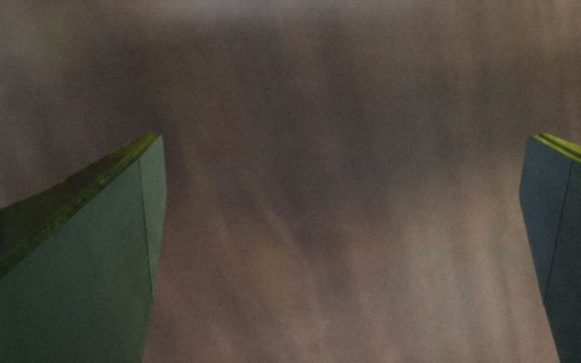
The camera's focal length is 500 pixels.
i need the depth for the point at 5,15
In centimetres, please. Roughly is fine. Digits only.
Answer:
22
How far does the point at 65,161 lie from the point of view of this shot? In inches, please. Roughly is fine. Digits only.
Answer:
10
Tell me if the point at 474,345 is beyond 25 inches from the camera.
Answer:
no
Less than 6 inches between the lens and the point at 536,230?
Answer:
yes
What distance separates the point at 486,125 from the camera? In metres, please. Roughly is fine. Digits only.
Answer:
0.25
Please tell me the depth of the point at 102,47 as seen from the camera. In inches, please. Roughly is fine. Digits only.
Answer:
9
